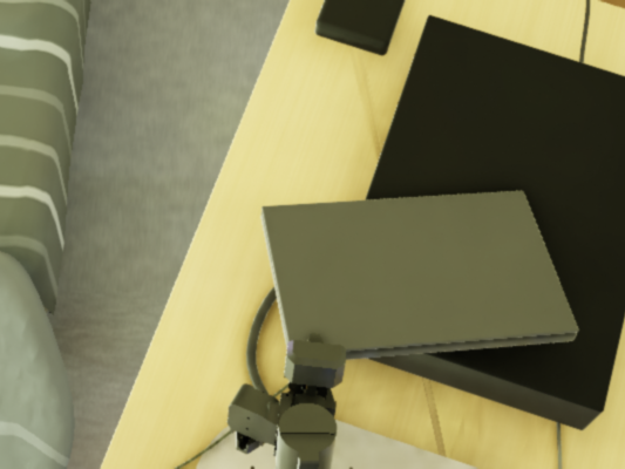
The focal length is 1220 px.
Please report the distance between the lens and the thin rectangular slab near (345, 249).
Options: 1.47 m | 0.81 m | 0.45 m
1.47 m
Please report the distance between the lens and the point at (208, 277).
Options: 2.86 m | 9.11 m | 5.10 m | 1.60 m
1.60 m
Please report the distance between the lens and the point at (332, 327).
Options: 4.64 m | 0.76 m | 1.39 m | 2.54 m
1.39 m
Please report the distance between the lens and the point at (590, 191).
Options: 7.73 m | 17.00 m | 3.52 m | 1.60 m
1.60 m
